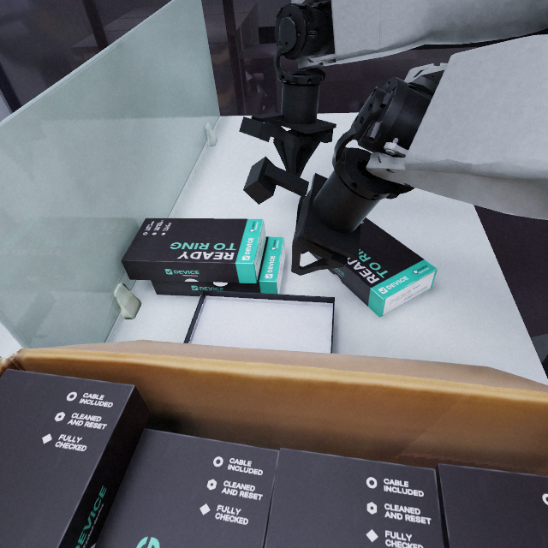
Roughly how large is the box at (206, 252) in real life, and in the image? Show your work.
Actual span ~ 20.4 cm
Endpoints: (126, 252), (262, 252)
Span in pixels = 262 - 126 = 136 px
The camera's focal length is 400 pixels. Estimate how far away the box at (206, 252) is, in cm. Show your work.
Depth = focal length * actual span / span in pixels = 400 * 20.4 / 136 = 60.0 cm
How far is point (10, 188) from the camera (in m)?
0.39
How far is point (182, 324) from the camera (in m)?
0.59
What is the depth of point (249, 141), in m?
1.00
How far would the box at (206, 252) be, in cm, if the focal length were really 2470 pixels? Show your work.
Depth = focal length * actual span / span in pixels = 2470 * 20.4 / 136 = 370.5 cm
